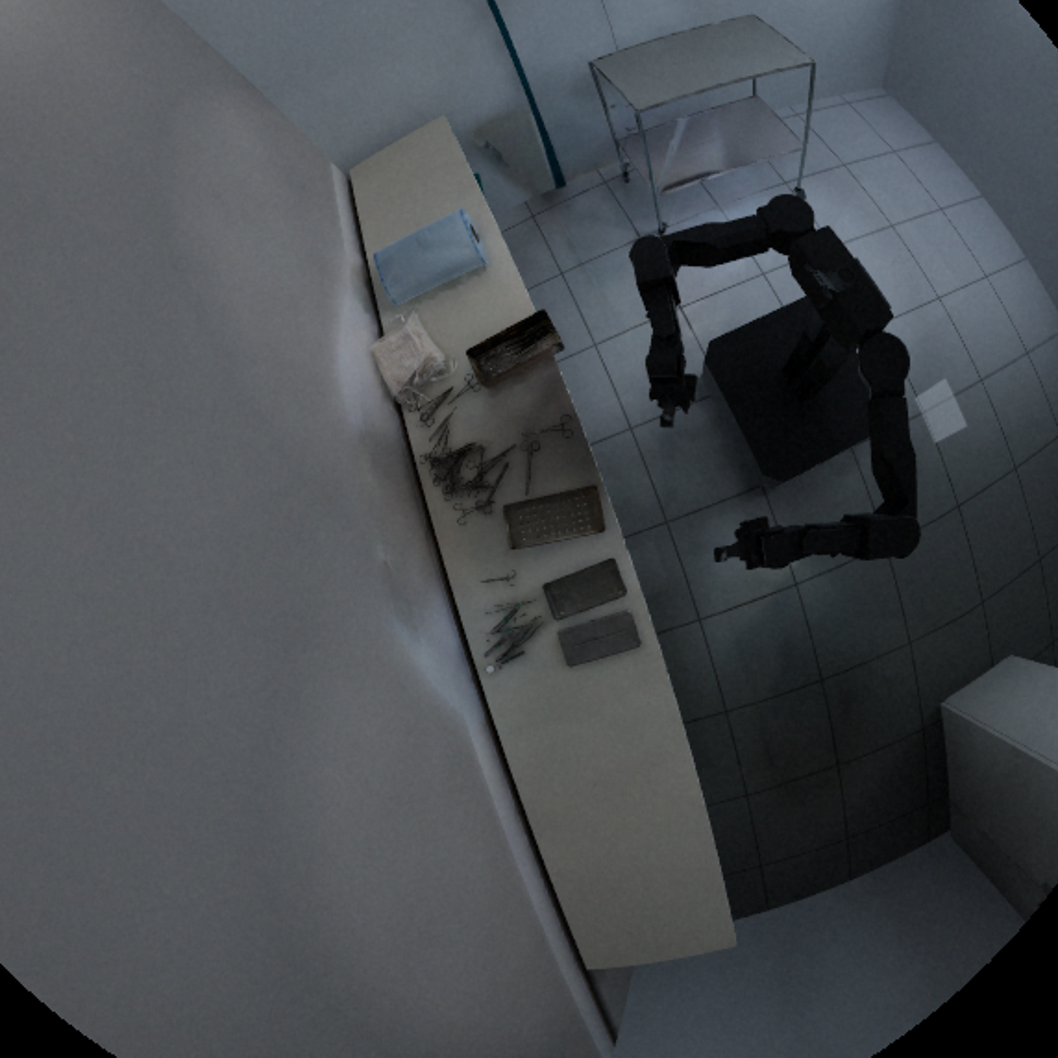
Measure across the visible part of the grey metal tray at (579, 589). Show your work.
True size ≈ 20.4 cm
Opposite edges: (547, 603), (621, 575)
Size in pixels = √((621 - 547)² + (603 - 575)²) = 79 px
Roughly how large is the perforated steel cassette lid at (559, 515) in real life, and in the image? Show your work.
True size ≈ 27.1 cm
Opposite edges: (504, 527), (602, 507)
Size in pixels = √((602 - 504)² + (527 - 507)²) = 100 px
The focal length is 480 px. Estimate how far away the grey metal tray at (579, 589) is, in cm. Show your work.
Distance = focal length × true size / size in pixels = 480 × 20.4 / 79 = 123.9 cm
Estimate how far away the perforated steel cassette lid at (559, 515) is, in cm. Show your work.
Distance = focal length × true size / size in pixels = 480 × 27.1 / 100 = 130.1 cm
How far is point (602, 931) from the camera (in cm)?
96.5
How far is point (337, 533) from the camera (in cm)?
100.2
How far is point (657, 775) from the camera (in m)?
1.04
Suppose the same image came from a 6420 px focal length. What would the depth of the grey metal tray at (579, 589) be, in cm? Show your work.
Distance = focal length × true size / size in pixels = 6420 × 20.4 / 79 = 1657.8 cm
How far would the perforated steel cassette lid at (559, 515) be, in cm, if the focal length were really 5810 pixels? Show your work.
Distance = focal length × true size / size in pixels = 5810 × 27.1 / 100 = 1574.5 cm
